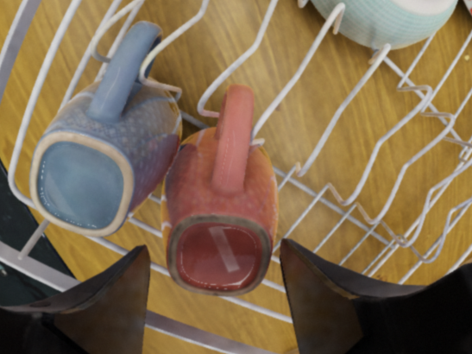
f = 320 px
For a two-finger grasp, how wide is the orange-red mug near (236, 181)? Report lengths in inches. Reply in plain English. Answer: The estimated width of the orange-red mug near (236, 181) is 2.3 inches.
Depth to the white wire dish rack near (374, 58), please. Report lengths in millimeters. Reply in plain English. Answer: The distance from the camera to the white wire dish rack near (374, 58) is 159 millimeters.
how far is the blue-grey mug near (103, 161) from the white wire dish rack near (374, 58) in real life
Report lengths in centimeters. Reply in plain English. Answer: A string stretched from the white wire dish rack near (374, 58) to the blue-grey mug near (103, 161) would measure 15.6 centimeters.
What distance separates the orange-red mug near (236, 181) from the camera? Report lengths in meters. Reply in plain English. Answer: The orange-red mug near (236, 181) lies at roughly 0.132 meters from the camera.
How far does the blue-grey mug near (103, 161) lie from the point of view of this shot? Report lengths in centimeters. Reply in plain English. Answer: The range from the camera to the blue-grey mug near (103, 161) is 11.0 centimeters.
